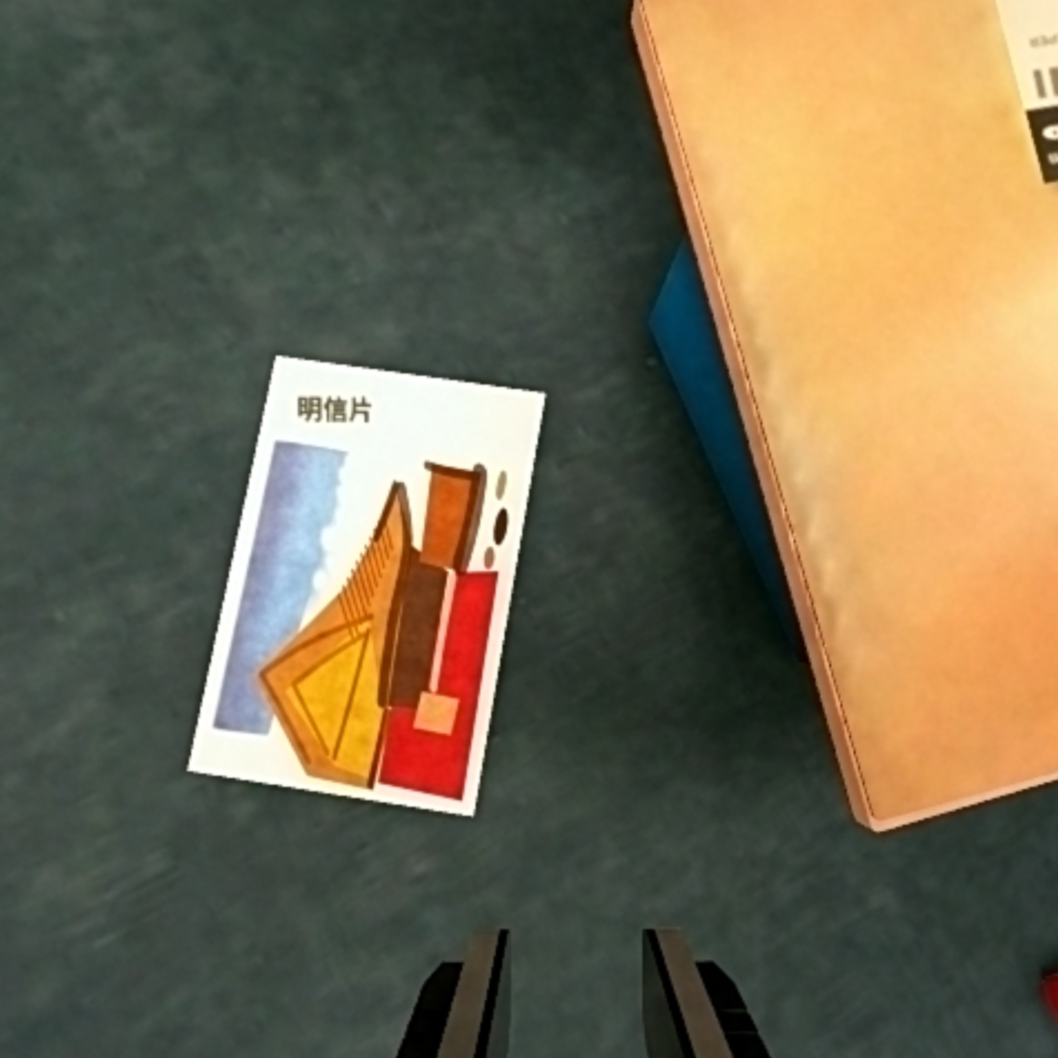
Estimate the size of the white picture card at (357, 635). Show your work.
Physical size ≈ 14.5 cm
Endpoints: (330, 793), (402, 373)
Size in pixels = sqrt((402 - 330)^2 + (793 - 373)^2) = 426 px
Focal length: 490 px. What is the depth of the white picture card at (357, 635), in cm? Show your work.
Distance from the camera = focal length * physical size / size in pixels = 490 * 14.5 / 426 = 16.7 cm
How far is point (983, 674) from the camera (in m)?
0.118
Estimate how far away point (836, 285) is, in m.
0.121
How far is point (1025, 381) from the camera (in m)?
0.123
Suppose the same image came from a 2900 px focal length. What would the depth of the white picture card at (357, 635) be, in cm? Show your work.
Distance from the camera = focal length * physical size / size in pixels = 2900 * 14.5 / 426 = 98.7 cm
